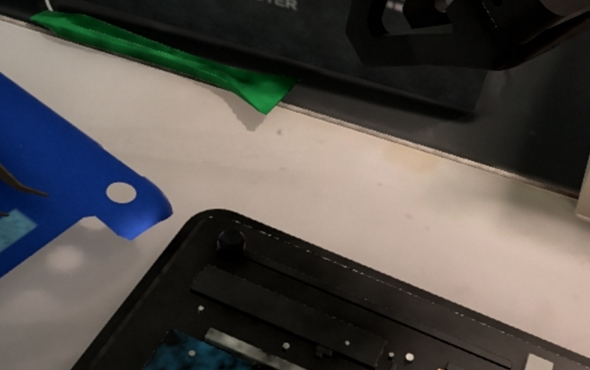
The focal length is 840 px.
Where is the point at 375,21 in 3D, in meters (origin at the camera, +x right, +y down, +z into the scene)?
(0.024, -0.049, 0.252)

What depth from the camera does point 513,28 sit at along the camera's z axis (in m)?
0.166

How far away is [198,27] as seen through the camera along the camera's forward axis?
413 millimetres

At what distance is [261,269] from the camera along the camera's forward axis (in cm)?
29.2

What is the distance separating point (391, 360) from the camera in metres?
0.271

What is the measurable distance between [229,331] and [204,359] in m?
0.013

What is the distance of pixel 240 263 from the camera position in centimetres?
29.3

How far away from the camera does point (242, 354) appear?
0.874 ft

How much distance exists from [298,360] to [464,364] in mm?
54

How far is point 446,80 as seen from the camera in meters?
0.386

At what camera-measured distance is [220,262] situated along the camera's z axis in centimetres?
29.2

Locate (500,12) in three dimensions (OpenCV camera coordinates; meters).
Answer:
(0.041, -0.035, 0.166)

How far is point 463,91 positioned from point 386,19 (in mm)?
54

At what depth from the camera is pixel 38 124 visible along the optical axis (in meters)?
0.311

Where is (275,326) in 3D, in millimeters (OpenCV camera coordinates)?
(-6, 45, 275)
